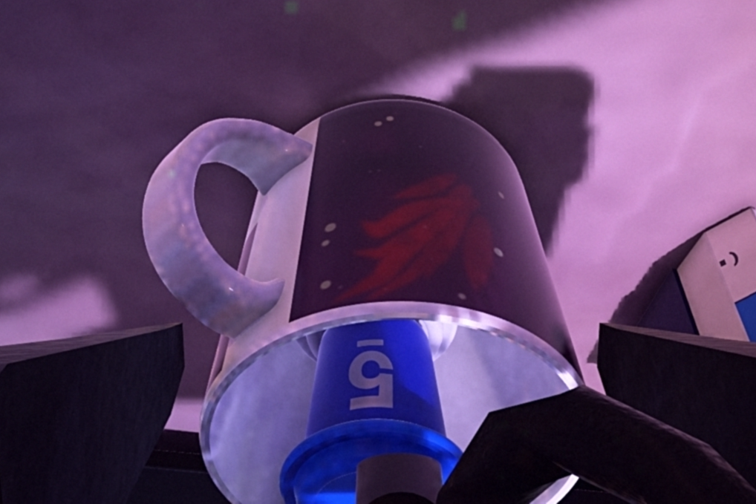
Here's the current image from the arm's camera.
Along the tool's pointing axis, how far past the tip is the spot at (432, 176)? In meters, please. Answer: Estimated 0.011 meters.
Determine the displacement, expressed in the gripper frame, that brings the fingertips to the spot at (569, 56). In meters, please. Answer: The fingertips need to go 0.042 meters to the right, 0.053 meters up and 0.040 meters forward.
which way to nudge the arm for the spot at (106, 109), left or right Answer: Left, that's it.
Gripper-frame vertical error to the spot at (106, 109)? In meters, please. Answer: The up/down move of the end effector in its own frame that lines it up with the spot at (106, 109) is 0.039 meters up.
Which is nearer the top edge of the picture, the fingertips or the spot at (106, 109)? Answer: The spot at (106, 109) is nearer the top of the picture than the fingertips.
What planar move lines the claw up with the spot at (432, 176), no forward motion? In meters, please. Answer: Roughly 0.009 meters to the right and 0.032 meters up.
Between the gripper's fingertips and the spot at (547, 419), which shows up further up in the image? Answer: In the image, the gripper's fingertips appear further up.
